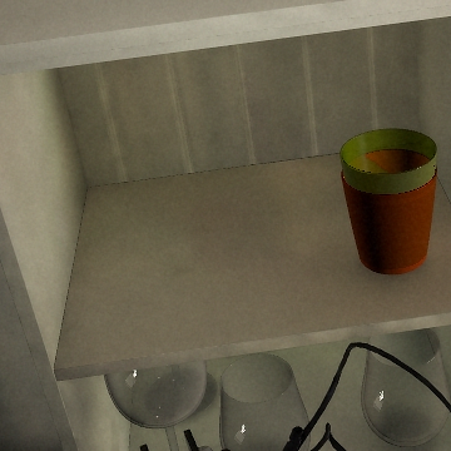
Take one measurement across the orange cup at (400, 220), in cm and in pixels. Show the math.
True span: about 6.5 cm
Edges: (351, 223), (432, 219)
Span in pixels = sqrt((432 - 351)^2 + (223 - 219)^2) = 81 px
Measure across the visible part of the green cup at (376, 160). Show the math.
True span: about 7.3 cm
Edges: (340, 160), (435, 160)
Span in pixels = 435 - 340 = 95 px
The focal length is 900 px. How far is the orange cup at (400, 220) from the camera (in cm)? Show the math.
Depth = focal length * true span / span in pixels = 900 * 6.5 / 81 = 72.2 cm
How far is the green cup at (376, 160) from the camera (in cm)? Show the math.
Depth = focal length * true span / span in pixels = 900 * 7.3 / 95 = 69.2 cm
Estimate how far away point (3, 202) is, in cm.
61.3
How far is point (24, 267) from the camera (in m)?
0.644
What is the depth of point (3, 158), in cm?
62.8
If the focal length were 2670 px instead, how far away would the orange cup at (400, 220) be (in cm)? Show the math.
Depth = focal length * true span / span in pixels = 2670 * 6.5 / 81 = 214.3 cm
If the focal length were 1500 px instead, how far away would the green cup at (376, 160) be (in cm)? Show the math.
Depth = focal length * true span / span in pixels = 1500 * 7.3 / 95 = 115.3 cm
